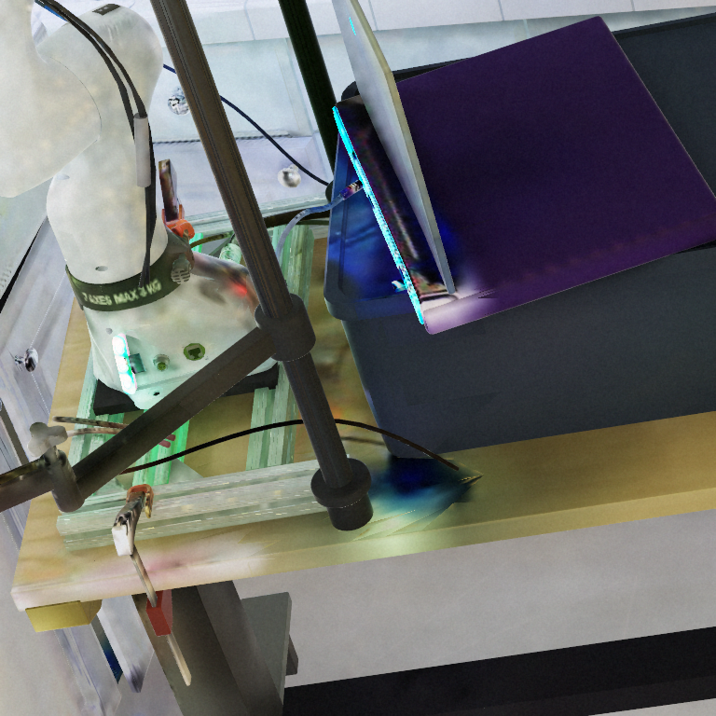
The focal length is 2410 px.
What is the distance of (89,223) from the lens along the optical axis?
2.439 m

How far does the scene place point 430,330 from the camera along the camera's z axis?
224.8cm

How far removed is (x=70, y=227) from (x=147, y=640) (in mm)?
958

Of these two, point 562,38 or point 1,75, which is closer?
point 1,75

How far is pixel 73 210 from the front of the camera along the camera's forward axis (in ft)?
8.016

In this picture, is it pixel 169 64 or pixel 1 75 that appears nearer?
pixel 1 75

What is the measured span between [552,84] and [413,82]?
15.6 cm

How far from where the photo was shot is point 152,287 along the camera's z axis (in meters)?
2.491

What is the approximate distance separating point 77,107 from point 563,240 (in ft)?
1.625

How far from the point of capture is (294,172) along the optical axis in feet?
10.043

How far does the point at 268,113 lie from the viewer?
3.036 m

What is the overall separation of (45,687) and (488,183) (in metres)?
1.016

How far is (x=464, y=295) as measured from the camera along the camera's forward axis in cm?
223.6

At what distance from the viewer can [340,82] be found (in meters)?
2.978

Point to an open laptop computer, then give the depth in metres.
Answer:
[583,130], 2.394 metres

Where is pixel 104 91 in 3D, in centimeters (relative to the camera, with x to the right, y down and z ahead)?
(-25.0, -26.3, 237.9)

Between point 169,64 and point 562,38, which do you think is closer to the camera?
point 562,38

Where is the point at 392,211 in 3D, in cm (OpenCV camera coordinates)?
(3.3, -14.4, 236.6)
